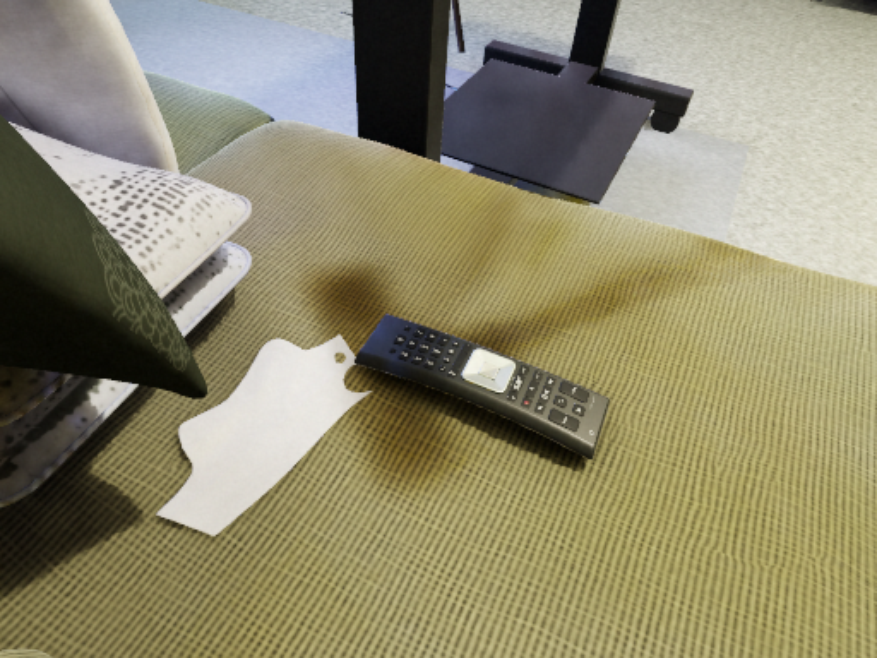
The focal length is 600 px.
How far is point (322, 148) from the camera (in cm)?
67.4
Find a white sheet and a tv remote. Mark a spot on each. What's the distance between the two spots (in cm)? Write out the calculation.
White sheet: at (256, 430), depth: about 44.2 cm
Tv remote: at (519, 393), depth: about 44.7 cm
Difference across the image: about 19.8 cm
Depth difference = 44.7 - 44.2 = 0.5 cm
Straight-line distance = sqrt(difference across the image^2 + depth difference^2) = sqrt(19.8^2 + 0.5^2) = 19.8 cm
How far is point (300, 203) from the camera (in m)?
0.613
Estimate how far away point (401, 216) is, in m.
0.608
